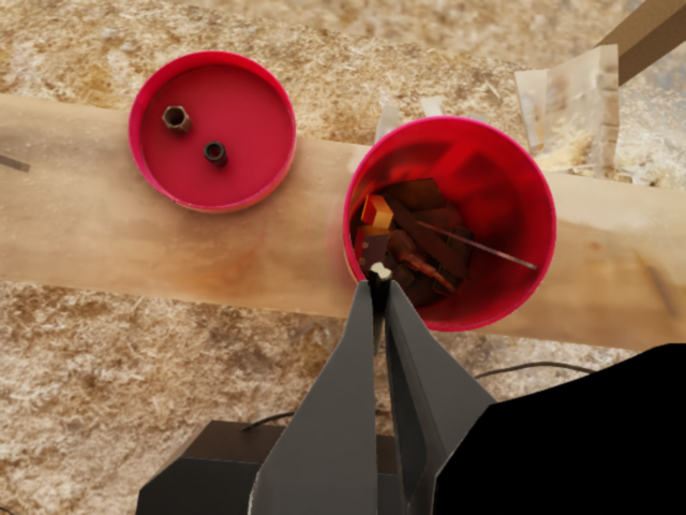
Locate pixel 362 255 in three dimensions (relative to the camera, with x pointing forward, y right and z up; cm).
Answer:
(24.7, 1.3, 0.1)

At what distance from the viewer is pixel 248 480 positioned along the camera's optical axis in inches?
26.96

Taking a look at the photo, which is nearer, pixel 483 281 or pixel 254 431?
pixel 483 281

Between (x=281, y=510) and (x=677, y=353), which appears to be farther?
(x=281, y=510)

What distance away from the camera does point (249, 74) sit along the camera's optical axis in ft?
0.991

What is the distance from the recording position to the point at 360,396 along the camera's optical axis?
0.256 feet

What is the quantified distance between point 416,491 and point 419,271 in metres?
0.213

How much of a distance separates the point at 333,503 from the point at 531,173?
0.670 feet

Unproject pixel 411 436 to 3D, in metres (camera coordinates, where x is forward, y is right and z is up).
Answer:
(0.111, 0.020, -0.051)

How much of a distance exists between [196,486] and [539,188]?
0.736 metres

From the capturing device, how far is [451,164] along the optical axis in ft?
0.856

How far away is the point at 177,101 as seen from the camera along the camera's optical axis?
0.296 m

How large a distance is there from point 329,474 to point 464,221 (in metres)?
0.265

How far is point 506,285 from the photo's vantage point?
231 mm

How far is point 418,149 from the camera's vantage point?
0.246 metres

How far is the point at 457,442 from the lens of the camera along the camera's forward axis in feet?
0.222

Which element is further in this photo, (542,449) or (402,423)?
(402,423)
